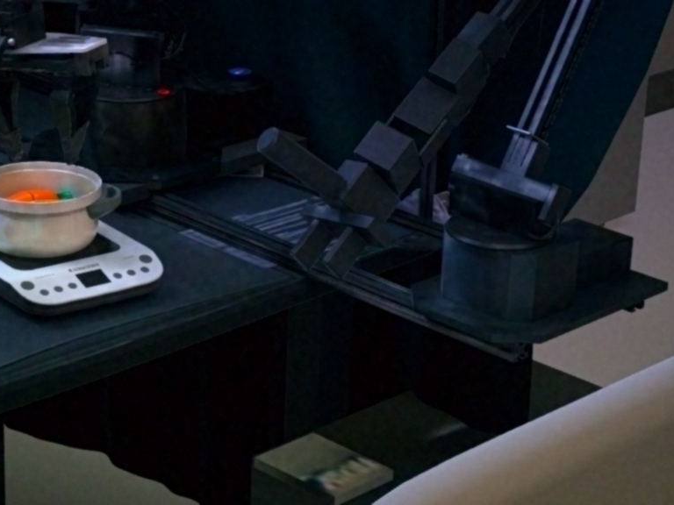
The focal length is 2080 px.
[request] Determine whether the white toy pot at x=62, y=227 or the surface at x=303, y=42 is closer to the camera.
[reply] white toy pot at x=62, y=227
[request] Determine whether the surface at x=342, y=496 or the surface at x=242, y=355 is closer to the camera.
[reply] surface at x=342, y=496
[request] How far is the surface at x=38, y=188 to the small carton at x=331, y=470, in feet?
[reply] 1.3
[request] From where this photo was taken, how far away is the surface at x=38, y=188, in feet?
[reply] 6.5
[request] how far is the white toy pot at x=62, y=227 from the surface at x=290, y=15 in real life
In feet, please.
[reply] 1.6
